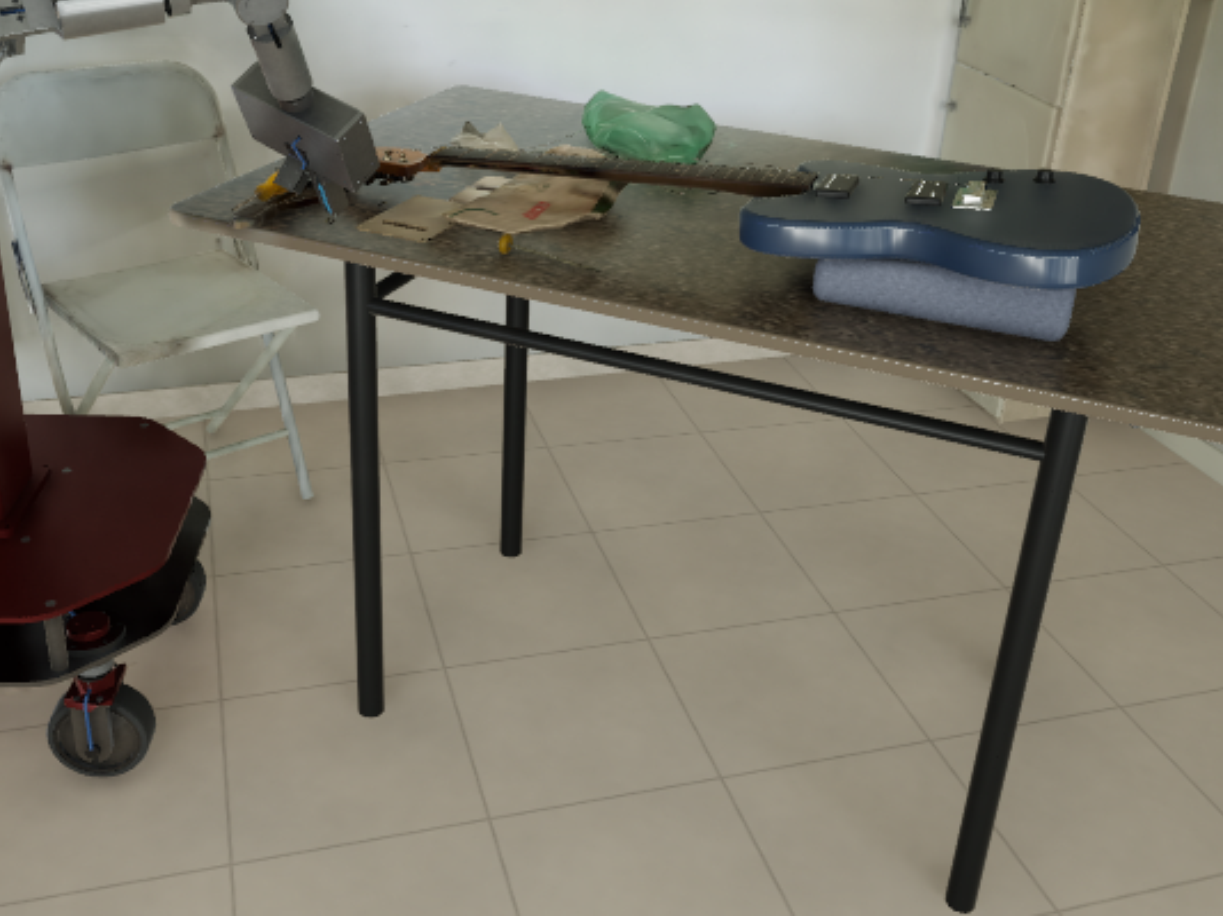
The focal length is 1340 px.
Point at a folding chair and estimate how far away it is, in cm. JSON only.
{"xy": [115, 324], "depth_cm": 207.0}
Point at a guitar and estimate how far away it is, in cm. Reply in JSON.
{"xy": [985, 243], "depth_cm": 128.3}
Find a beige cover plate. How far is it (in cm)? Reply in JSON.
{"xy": [431, 218], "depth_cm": 155.9}
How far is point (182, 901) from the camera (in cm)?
159.8
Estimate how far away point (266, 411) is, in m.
2.737
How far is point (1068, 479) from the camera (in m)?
1.390
